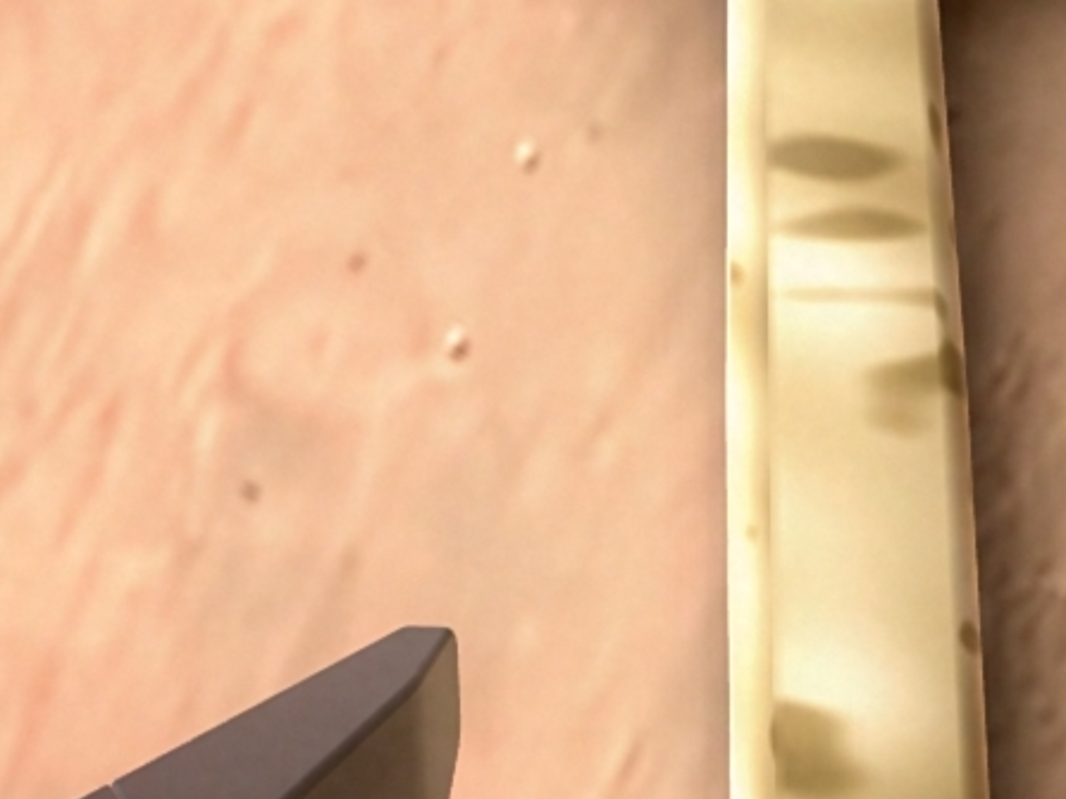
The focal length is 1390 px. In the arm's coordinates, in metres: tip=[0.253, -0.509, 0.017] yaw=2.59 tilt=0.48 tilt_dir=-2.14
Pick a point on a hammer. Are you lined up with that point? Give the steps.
Hammer: pixel (838, 115)
Where the gripper would land: (780, 692)
Error right in the image ≈ 0.005 m
Error up in the image ≈ 0.055 m
Image right, in the arm's axes = (cos(yaw), sin(yaw)) = (cos(2.59), sin(2.59)) = (-0.852, 0.524)
Image up, in the arm's axes = (-sin(yaw), cos(yaw)) = (-0.524, -0.852)
Move = error right * image right + error up * image up = 0.005 * (-0.852, 0.524) + 0.055 * (-0.524, -0.852) = (-0.033, -0.044) m
New position = tip + move = (0.253, -0.509) + (-0.033, -0.044) = (0.220, -0.553) m
Distance to move = sqrt((-0.033)^2 + (-0.044)^2) = 0.055 m
Lined up (within 0.02 m)? 0.055 >= 0.02, so no
